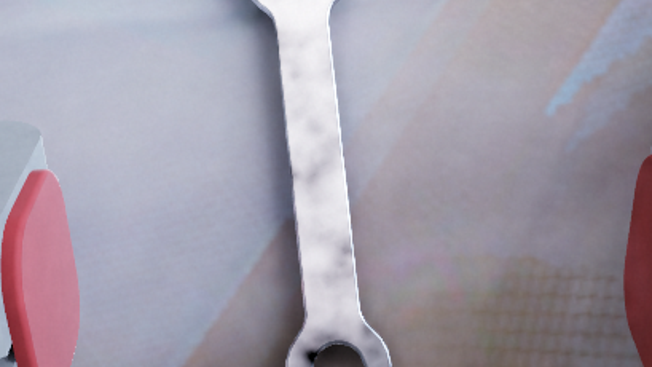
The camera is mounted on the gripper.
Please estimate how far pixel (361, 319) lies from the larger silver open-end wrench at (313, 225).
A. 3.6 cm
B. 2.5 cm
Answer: B
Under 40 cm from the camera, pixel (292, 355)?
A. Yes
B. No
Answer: A
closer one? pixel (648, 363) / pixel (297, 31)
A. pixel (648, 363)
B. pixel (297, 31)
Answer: A
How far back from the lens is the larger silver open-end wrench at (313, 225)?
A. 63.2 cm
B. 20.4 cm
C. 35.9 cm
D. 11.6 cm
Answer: B
